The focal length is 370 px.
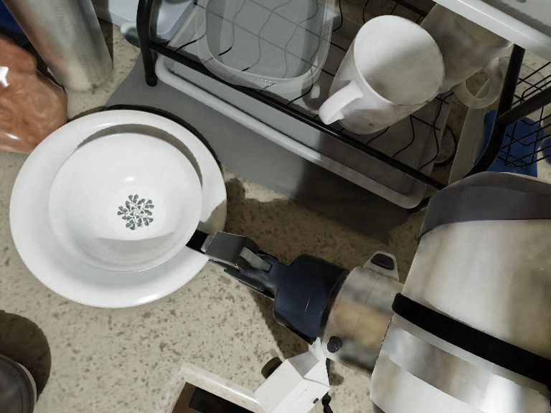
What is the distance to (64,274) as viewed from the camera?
0.38 m

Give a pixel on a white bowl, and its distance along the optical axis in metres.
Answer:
(114, 202), 0.432 metres

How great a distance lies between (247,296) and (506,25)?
1.203 ft

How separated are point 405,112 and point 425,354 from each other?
0.27 m

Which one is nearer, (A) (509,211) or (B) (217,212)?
(A) (509,211)

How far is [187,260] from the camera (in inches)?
16.10

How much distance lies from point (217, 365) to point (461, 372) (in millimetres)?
310

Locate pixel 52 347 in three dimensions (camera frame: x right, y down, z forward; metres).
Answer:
(-0.243, 0.154, 0.399)

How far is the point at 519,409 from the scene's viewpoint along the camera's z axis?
0.571 ft

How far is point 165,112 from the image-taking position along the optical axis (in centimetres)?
47.9

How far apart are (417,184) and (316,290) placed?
0.25 meters

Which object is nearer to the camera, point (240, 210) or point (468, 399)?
point (468, 399)

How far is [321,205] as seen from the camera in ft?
1.62

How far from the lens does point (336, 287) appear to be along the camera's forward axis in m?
0.33

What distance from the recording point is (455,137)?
0.56 m

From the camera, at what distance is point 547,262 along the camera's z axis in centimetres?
17.7

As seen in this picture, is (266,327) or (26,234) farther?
(266,327)

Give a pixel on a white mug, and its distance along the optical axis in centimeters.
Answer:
(364, 96), 37.8 centimeters

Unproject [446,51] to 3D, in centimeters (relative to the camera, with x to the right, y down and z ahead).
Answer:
(20.0, -18.2, 42.8)

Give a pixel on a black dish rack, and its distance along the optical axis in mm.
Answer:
[146,40], 409 mm
